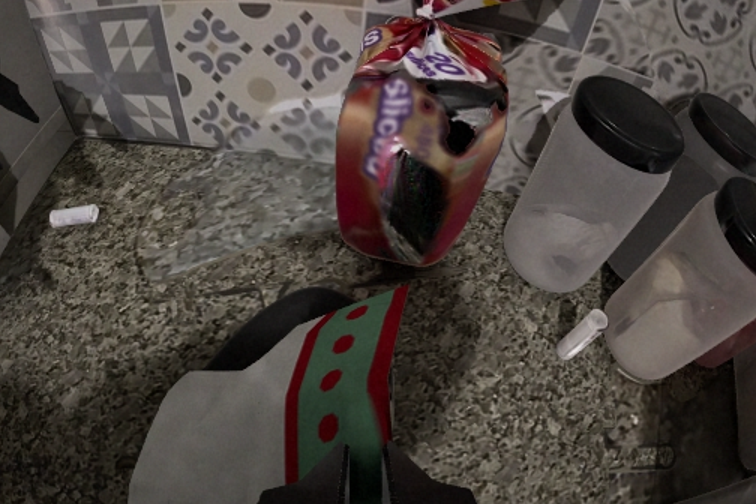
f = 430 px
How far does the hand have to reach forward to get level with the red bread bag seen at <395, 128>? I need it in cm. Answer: 15.7 centimetres
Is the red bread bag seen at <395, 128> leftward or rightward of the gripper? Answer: right
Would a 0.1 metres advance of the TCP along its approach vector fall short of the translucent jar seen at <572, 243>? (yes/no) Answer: yes
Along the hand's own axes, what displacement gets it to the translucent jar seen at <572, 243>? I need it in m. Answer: right by 0.160 metres / up by 0.046 metres / forward by 0.207 metres
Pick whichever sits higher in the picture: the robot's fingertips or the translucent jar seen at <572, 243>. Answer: the translucent jar seen at <572, 243>
